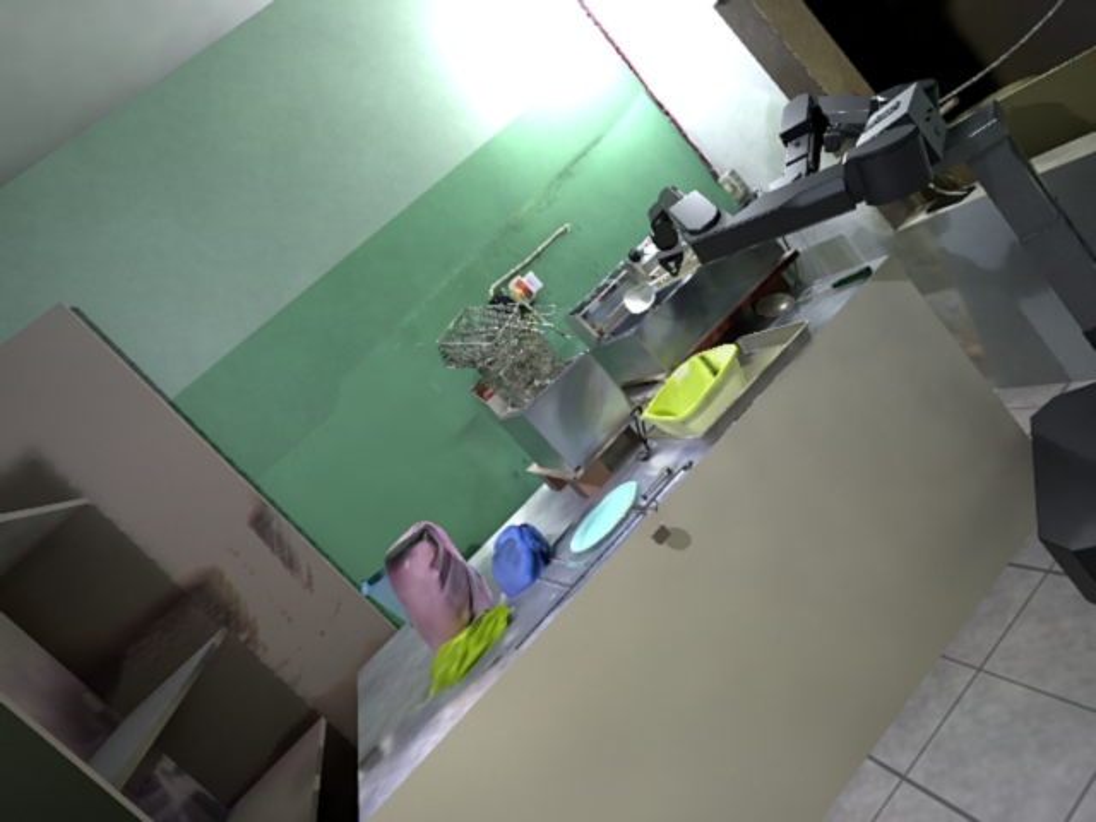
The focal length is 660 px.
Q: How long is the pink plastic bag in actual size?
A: My estimate is 0.30 m.
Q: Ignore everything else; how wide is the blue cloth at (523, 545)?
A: I'd put it at 0.17 m.
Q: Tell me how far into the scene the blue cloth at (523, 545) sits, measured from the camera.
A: Roughly 1.76 m.
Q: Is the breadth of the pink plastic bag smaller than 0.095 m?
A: no
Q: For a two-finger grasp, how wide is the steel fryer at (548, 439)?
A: I'd estimate 0.22 m.
